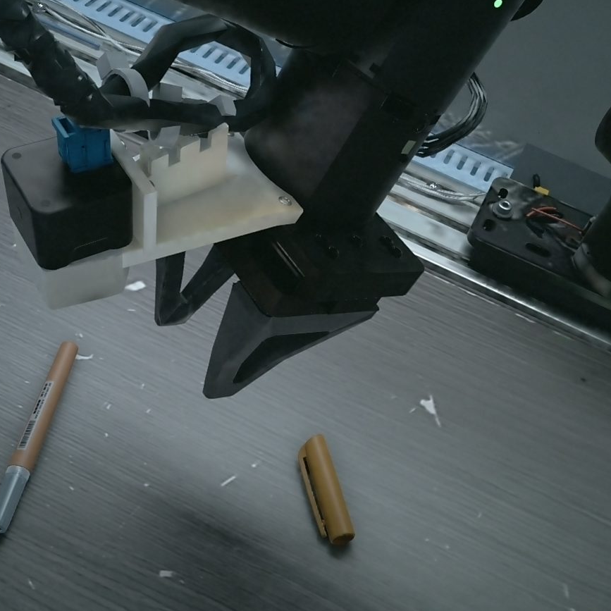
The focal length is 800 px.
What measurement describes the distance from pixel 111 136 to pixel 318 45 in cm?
7.1

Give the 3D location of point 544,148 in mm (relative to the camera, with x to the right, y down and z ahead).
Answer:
(191, -126, 644)

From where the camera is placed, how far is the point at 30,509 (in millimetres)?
395

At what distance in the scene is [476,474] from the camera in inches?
17.73

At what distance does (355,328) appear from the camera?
0.501 m

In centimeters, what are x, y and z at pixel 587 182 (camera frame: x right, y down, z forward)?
(21.0, -9.2, 59.9)

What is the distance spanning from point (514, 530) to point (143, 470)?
20.1cm

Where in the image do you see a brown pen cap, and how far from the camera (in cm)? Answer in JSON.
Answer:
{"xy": [330, 486], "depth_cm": 41.6}

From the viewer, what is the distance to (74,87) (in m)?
0.199

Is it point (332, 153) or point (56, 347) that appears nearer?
point (332, 153)

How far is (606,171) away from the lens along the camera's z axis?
2.095ft

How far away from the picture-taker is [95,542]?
1.282 ft

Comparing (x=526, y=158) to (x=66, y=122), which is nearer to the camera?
(x=66, y=122)

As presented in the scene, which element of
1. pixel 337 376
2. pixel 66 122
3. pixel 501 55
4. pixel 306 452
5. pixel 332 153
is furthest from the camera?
pixel 501 55

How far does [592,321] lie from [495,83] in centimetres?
25.1

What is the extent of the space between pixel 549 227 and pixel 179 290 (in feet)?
0.977

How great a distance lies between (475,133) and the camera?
64.0 cm

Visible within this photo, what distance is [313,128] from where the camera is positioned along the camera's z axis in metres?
0.273
